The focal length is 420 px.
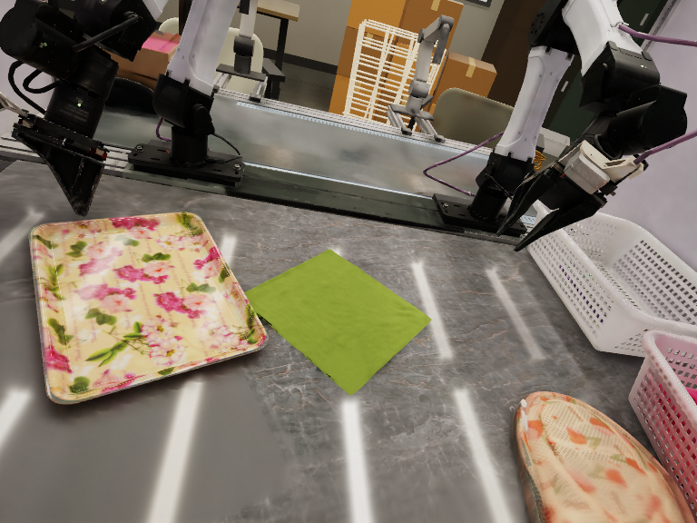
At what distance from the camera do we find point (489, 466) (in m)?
0.452

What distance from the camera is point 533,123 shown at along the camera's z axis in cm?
77.5

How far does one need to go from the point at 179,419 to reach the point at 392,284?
0.370m

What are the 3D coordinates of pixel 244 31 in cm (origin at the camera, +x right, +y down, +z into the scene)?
(-33.1, -73.3, 133.5)

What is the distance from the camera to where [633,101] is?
1.664ft

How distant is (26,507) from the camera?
326mm

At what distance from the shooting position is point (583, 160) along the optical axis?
46.2cm

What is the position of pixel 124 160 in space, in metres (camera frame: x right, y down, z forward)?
(-0.421, -0.190, 0.787)

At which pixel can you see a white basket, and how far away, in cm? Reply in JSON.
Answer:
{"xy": [627, 236], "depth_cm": 88.0}

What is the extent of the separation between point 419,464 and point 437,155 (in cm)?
95.2

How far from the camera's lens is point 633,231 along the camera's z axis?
0.873 metres

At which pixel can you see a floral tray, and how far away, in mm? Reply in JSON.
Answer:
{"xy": [169, 277], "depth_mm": 555}

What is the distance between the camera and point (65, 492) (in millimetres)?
340

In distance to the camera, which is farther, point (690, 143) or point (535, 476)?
point (690, 143)

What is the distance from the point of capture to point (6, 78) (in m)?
0.738

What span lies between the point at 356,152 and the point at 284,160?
0.737 feet

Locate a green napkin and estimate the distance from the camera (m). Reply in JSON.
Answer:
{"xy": [348, 305], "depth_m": 0.601}

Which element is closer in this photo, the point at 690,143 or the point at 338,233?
the point at 338,233

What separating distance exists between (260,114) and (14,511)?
3.278 feet

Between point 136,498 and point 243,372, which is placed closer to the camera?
point 136,498
